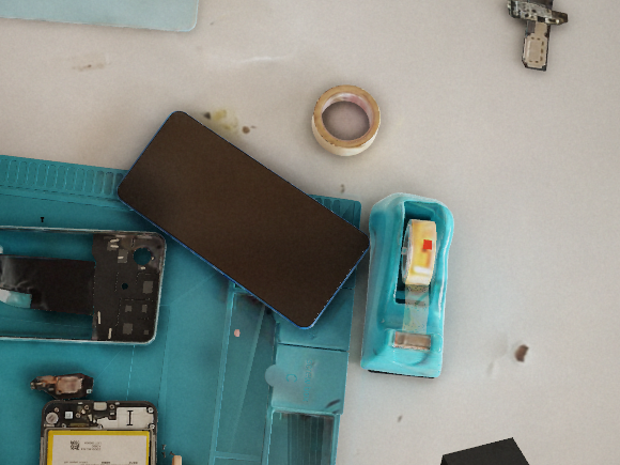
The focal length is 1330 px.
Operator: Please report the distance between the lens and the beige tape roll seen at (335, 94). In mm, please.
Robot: 916
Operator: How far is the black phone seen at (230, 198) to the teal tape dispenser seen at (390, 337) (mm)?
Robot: 148
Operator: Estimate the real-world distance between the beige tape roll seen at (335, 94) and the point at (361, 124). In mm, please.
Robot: 31
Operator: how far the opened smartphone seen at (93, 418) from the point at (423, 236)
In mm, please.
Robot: 243
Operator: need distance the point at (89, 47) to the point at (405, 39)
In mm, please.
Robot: 224
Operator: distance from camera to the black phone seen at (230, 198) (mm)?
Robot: 894
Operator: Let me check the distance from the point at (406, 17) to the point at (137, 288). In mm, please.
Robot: 274
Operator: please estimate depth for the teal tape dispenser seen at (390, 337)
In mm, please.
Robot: 840
